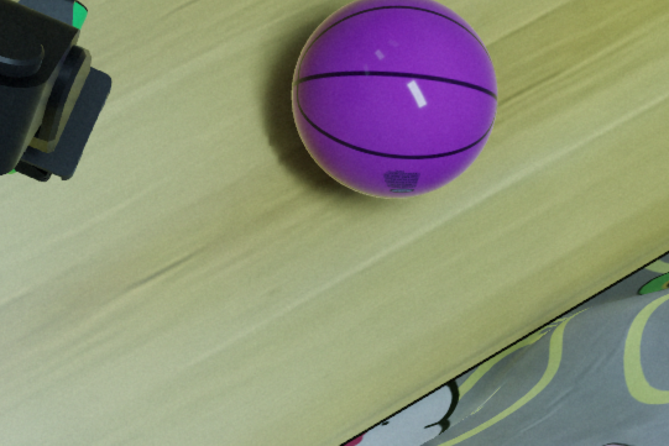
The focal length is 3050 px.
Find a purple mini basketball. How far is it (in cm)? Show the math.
Position in the image: (422, 125)
Opposite edges: (291, 95), (498, 95)
Span in the image = 498 - 291 = 207 px
Physical span ≈ 13.0 cm
Depth = focal length · physical span / span in the image = 3050 · 13.0 / 207 = 191.5 cm
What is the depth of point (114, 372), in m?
1.925
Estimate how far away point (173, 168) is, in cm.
195.4
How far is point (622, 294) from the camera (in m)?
2.162
